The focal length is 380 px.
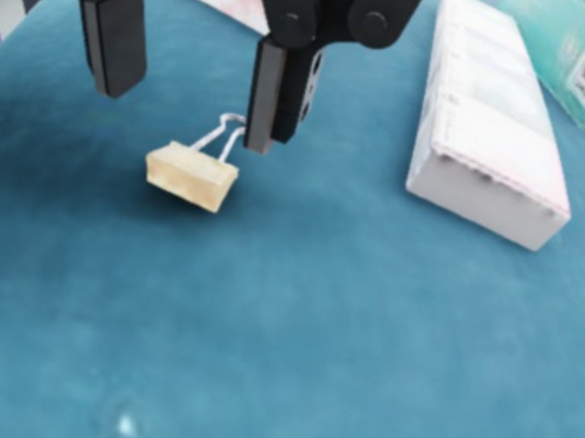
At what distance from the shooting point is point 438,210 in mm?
169

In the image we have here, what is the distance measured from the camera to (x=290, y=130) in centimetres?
10.6

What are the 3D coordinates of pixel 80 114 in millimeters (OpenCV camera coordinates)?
(-105, -51, 163)

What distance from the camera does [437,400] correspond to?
0.118m

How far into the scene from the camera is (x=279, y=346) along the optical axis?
0.397 feet

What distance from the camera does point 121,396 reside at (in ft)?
0.329

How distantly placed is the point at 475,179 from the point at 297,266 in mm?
85

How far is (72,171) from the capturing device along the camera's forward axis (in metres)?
0.143

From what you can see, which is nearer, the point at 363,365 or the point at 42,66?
the point at 363,365

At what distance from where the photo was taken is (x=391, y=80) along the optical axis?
22.8 centimetres

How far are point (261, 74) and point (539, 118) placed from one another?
0.601 ft

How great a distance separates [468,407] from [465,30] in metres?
0.251

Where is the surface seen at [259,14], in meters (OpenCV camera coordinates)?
(-0.020, -0.133, 0.223)

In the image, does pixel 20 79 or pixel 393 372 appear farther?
pixel 20 79

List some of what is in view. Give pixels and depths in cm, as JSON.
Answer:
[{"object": "yellow binder clip", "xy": [199, 182], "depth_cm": 13.6}]

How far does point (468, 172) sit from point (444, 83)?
0.061 meters

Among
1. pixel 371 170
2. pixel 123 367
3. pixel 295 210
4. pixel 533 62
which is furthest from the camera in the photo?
pixel 533 62

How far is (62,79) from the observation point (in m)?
0.175
